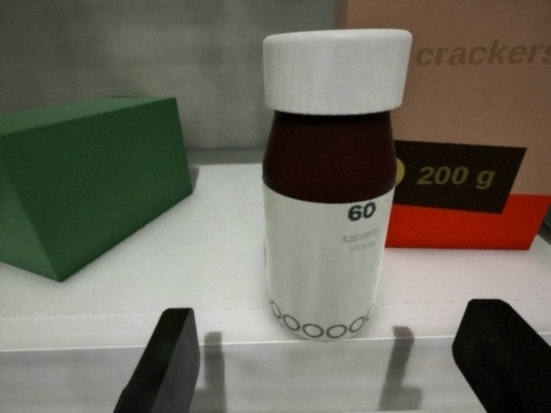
Pixel (224, 228) sits 20.4 cm from the camera.
Of pixel (239, 297) and the small bottle seen at (316, 216), the camera is closer to the small bottle seen at (316, 216).
Relative to the camera, pixel (22, 380) sits at a depth of 13.2 cm.
Comparing how far pixel (267, 86) and pixel (170, 292) are from the camera, the farther is pixel (170, 292).
Pixel (514, 115) appears at a camera distance of 13.7 cm.
